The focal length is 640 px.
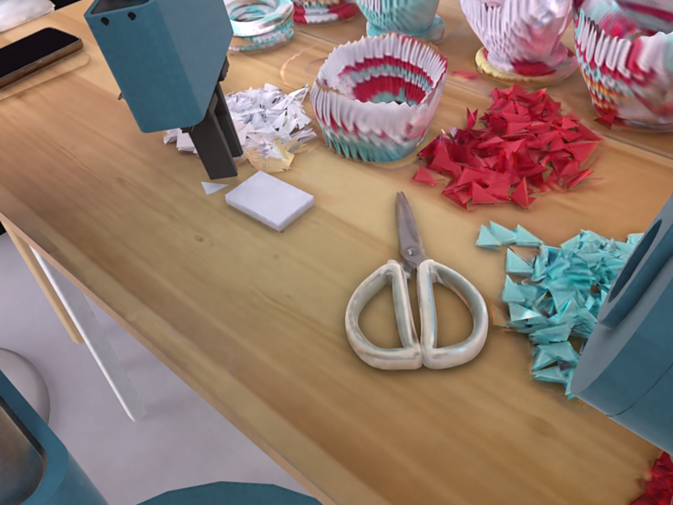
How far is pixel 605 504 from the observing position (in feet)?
1.078

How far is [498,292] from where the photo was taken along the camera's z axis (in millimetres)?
439

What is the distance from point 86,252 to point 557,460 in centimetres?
37.4

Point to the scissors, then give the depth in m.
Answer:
(409, 239), 0.472 m

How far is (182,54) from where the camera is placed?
407 mm

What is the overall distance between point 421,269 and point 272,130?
22.3 cm

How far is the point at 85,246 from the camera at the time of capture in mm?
513

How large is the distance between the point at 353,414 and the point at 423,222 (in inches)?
6.94

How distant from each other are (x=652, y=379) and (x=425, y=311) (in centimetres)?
28.1

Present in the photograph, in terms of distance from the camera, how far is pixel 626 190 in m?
0.502

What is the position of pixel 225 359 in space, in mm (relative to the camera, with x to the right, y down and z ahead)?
(-72, 70, 419)

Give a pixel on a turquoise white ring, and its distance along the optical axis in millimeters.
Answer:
(279, 42), 732 millimeters

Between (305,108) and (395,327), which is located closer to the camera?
(395,327)

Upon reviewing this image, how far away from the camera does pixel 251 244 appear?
497 millimetres

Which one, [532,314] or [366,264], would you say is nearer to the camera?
[532,314]

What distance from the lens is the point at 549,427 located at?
36.3 cm

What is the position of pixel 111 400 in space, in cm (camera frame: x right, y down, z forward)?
(-45.9, 30.1, 130.2)

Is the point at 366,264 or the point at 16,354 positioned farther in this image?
the point at 16,354

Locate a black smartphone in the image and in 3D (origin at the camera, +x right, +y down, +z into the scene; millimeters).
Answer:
(57, 40), at (-340, -258, 779)

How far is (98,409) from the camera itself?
50.74 inches
